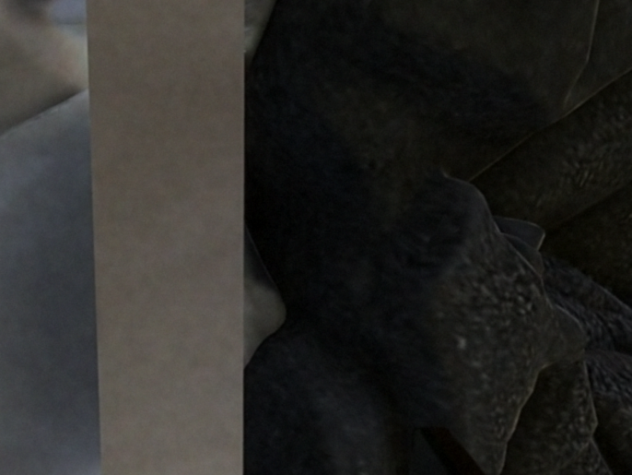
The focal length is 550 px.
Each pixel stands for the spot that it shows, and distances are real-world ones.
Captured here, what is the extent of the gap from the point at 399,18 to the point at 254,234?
0.134 meters

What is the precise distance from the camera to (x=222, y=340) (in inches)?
3.87

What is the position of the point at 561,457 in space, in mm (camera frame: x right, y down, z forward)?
(92, 84, 217)

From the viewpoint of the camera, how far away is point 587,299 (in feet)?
0.985

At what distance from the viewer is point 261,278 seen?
24.0 centimetres

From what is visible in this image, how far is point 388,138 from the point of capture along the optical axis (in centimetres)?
20.4

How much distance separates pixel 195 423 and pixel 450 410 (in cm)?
10.7

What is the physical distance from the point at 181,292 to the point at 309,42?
5.33 inches

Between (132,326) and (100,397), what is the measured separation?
1.5cm

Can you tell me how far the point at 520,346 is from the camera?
7.40 inches

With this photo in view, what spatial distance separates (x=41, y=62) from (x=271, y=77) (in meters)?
0.086

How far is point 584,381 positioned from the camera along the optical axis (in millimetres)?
218

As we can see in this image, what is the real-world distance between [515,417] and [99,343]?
15.2 cm

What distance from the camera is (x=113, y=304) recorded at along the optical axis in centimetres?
9.5

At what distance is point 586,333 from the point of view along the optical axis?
0.282 m

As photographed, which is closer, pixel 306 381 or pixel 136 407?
pixel 136 407

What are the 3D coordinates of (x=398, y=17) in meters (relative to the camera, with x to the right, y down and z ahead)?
(0.023, -0.064, 0.181)

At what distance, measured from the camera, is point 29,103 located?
0.686ft

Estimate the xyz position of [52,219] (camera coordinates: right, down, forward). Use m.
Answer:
(-0.098, -0.007, 0.195)
